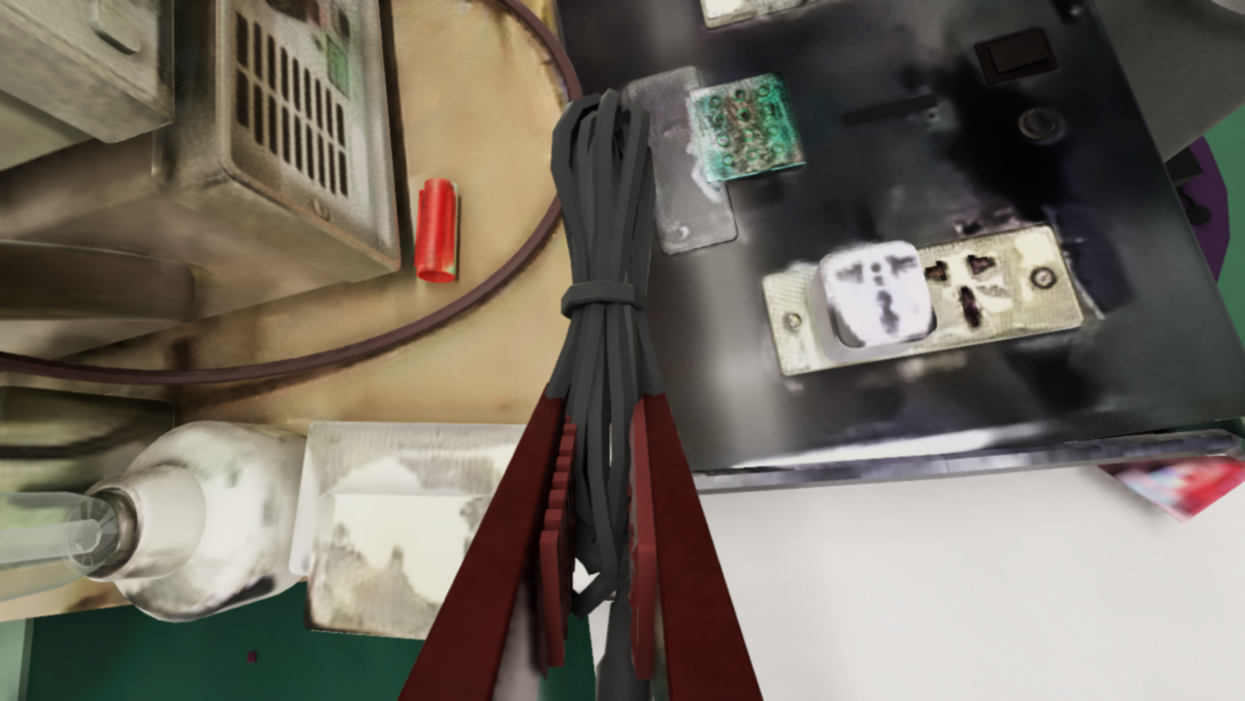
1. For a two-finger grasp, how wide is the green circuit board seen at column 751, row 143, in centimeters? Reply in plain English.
My estimate is 5.1 cm.
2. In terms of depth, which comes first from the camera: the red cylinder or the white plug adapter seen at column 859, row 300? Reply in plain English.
Pretty sure it's the white plug adapter.
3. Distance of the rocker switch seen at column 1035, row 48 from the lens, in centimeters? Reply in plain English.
Maybe 24.1 cm.
